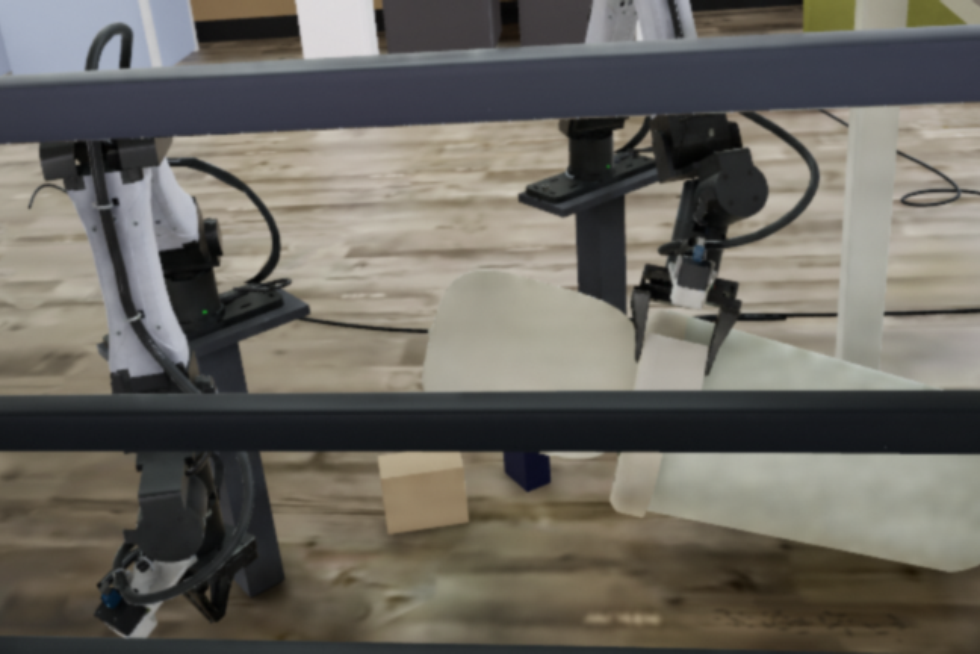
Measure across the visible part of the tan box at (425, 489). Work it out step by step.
Actual span ≈ 11.1 cm
Endpoints: (382, 495), (465, 484)
Apparent span = sqrt((465 - 382)^2 + (495 - 484)^2) = 84 px
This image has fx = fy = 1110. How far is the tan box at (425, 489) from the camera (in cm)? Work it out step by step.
Distance = focal length * actual span / apparent span = 1110 * 11.1 / 84 = 146.7 cm
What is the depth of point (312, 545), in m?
1.491
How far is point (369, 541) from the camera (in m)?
1.488
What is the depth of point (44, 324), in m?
2.202
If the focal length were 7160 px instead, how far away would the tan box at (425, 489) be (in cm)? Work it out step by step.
Distance = focal length * actual span / apparent span = 7160 * 11.1 / 84 = 946.1 cm
